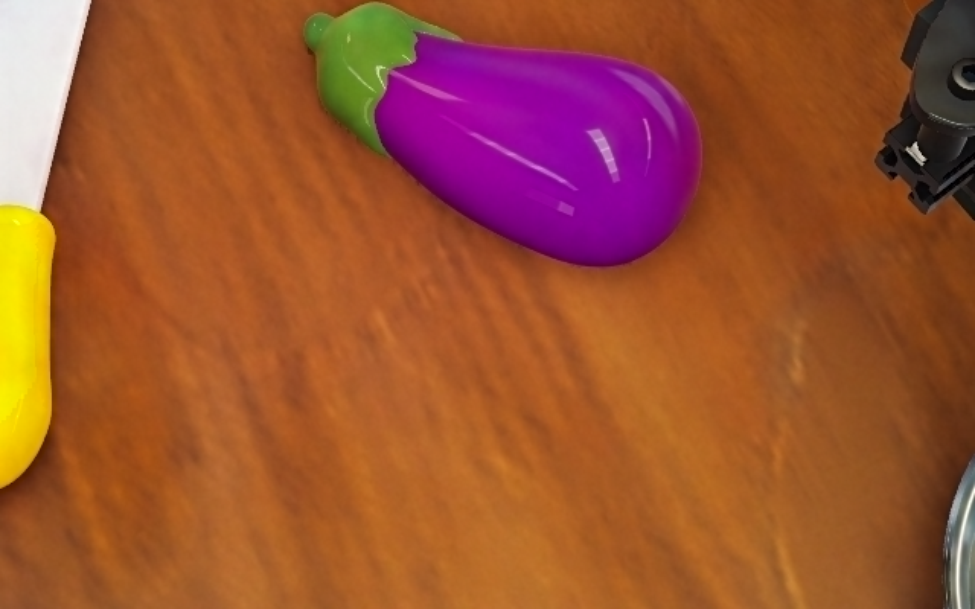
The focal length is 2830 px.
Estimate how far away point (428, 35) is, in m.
0.53
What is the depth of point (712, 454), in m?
0.50
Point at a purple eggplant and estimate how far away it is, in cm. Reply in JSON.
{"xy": [599, 160], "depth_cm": 50.7}
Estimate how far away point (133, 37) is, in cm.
54.3
